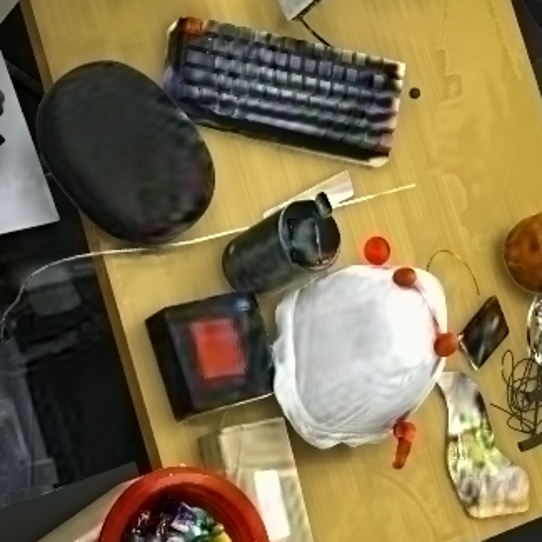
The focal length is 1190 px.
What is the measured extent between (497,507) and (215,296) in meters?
0.47

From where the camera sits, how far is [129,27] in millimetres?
1384

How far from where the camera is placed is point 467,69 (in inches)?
66.11

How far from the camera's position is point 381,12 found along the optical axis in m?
1.62

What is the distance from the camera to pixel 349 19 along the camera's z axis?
1.58m

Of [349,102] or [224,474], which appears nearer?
[224,474]

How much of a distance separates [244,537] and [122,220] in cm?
35.4

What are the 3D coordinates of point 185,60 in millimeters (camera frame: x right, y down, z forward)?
(-97, -239, 1366)

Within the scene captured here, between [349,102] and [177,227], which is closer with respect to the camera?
[177,227]

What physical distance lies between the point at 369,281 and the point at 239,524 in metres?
0.30

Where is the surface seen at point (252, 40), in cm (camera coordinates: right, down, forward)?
(-2.1, -27.4, 142.6)

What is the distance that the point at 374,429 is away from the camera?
129.1 cm

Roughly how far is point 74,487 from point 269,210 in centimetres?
40.2

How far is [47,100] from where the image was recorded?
1241 millimetres

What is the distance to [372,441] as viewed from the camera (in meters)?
1.32

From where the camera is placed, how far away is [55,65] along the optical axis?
4.316 feet

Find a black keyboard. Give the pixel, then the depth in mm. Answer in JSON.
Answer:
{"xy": [277, 97], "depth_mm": 1433}

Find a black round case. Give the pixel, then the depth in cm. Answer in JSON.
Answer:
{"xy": [125, 157], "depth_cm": 124.4}

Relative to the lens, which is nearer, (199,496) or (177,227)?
(199,496)
